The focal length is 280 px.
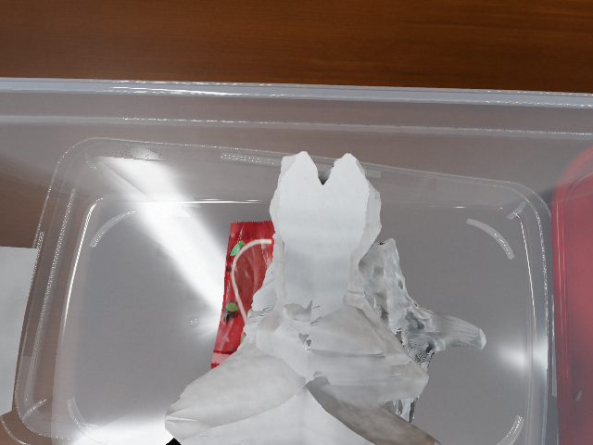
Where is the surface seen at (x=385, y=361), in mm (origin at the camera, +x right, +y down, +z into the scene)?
(15, 23, 47)

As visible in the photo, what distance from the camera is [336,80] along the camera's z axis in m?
0.20

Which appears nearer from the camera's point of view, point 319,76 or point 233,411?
point 233,411

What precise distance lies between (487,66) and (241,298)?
0.23 m

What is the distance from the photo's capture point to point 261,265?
0.579 feet

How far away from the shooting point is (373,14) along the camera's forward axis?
20.5 centimetres

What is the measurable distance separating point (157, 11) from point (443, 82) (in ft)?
0.71

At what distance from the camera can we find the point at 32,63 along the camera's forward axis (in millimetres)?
219

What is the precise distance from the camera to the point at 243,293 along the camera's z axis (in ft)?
0.56

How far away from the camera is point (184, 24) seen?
0.21 m

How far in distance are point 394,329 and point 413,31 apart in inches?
8.37

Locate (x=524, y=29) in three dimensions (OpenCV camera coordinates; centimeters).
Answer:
(16.5, -13.9, 19.6)

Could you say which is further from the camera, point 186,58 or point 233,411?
point 186,58

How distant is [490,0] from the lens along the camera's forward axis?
200mm

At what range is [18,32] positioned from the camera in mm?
223

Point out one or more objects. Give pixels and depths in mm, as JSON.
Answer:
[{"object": "white crumpled tissue", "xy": [372, 345], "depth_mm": 46}]

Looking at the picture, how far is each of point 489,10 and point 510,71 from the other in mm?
49

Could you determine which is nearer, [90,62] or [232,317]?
[232,317]
